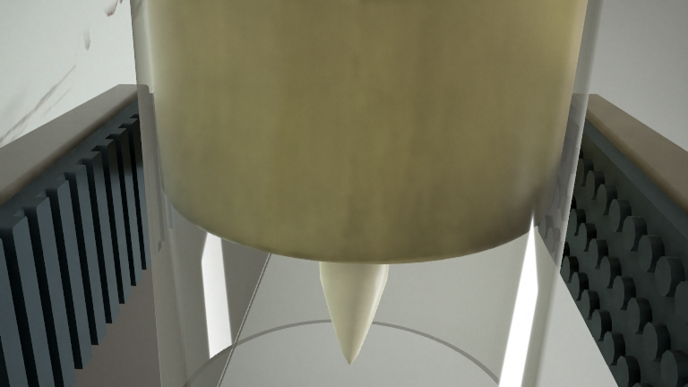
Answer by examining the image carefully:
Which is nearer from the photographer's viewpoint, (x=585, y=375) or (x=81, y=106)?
(x=81, y=106)

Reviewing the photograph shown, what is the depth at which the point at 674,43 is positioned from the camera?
1618mm

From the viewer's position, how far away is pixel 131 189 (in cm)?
8.2

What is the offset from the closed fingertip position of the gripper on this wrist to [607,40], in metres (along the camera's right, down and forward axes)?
(0.590, -0.337, 1.494)

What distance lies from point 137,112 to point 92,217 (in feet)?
0.061

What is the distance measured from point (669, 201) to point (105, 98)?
6.6cm

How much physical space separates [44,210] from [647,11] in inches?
69.32

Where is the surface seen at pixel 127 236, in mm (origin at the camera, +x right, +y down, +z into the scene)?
(-25, 5, 83)

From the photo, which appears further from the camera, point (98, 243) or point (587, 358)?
point (587, 358)

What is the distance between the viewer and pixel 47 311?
62mm

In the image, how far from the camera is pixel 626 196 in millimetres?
67

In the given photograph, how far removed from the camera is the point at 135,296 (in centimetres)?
96.9

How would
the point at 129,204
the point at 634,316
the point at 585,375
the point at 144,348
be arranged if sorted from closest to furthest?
the point at 634,316
the point at 129,204
the point at 144,348
the point at 585,375

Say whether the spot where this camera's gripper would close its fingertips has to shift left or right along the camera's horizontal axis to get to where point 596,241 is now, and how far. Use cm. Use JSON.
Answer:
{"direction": "right", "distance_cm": 2.4}

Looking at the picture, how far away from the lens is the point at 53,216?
6.3cm

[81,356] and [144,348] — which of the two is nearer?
[81,356]

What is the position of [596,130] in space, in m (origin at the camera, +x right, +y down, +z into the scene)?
(0.029, -0.007, 0.082)

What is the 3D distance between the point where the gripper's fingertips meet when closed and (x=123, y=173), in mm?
34

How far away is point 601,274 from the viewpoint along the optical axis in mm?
71

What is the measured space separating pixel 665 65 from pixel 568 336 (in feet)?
2.129

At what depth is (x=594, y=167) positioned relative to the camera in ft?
0.252

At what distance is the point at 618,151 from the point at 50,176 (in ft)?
0.185

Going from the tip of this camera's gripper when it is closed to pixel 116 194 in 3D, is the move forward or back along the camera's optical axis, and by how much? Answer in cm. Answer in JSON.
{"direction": "back", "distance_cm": 2.5}

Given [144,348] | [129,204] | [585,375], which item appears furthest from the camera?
[585,375]

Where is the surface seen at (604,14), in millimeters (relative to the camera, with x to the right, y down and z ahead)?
(585, -402, 1600)

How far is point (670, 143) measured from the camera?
0.244ft
